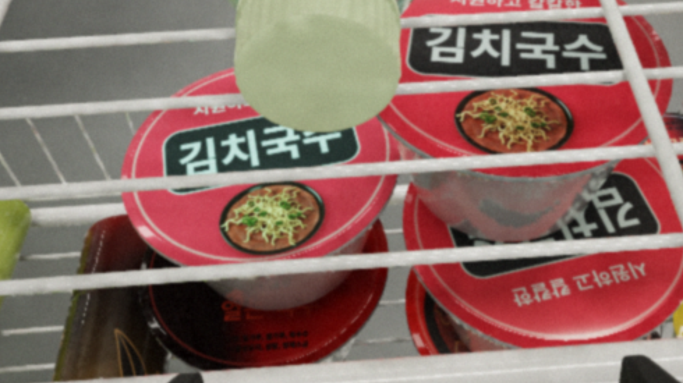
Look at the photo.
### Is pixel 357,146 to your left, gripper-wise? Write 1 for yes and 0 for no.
1

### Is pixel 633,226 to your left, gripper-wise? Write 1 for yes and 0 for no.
0

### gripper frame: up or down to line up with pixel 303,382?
The gripper should go down.

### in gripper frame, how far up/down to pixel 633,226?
You'd move 9.8 cm down.

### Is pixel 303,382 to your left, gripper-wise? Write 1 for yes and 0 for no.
1

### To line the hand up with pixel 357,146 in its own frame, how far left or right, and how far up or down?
Move 1.7 cm left and 8.4 cm down.

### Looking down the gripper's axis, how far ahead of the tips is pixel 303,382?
Roughly 1.8 cm ahead of the tips.

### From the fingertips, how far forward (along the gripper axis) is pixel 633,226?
Looks like 18.3 cm.

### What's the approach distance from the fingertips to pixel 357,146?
Estimated 22.9 cm.

